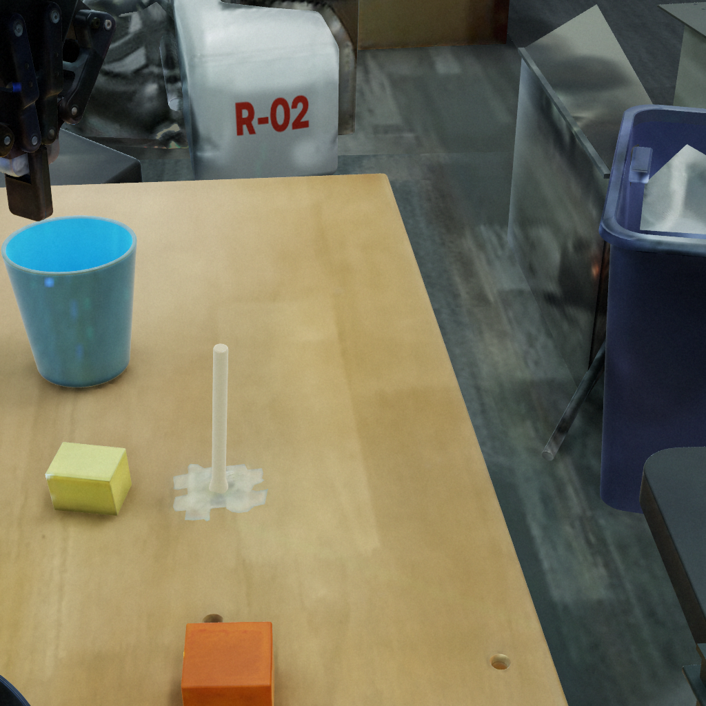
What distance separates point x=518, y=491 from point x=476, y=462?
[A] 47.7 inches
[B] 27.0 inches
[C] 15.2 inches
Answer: A
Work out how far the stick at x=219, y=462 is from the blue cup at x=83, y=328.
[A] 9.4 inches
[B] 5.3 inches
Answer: B
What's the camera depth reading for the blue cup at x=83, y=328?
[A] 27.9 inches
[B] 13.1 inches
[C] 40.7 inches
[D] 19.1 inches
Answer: A
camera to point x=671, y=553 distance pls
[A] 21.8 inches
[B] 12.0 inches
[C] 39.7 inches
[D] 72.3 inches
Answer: A
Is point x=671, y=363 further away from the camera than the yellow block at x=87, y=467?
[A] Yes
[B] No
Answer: A
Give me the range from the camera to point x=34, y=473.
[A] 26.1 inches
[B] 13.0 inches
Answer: A
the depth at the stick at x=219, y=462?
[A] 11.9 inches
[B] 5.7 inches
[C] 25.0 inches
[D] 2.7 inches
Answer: C
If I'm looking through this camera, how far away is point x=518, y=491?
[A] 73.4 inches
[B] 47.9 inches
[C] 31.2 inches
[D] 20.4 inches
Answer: A
